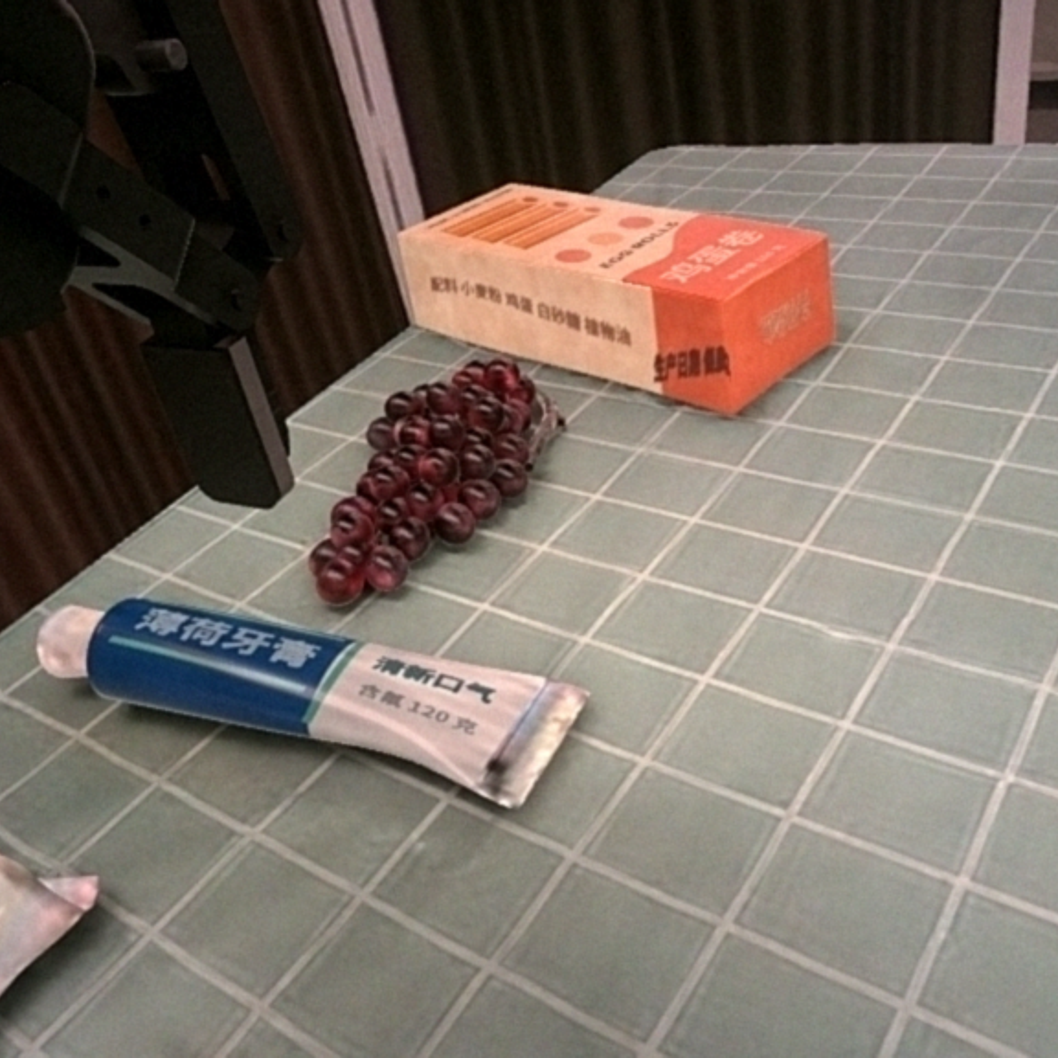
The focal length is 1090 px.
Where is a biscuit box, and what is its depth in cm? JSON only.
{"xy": [709, 283], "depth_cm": 46.7}
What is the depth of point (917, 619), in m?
0.356
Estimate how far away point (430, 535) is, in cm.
44.5
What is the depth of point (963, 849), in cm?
28.3
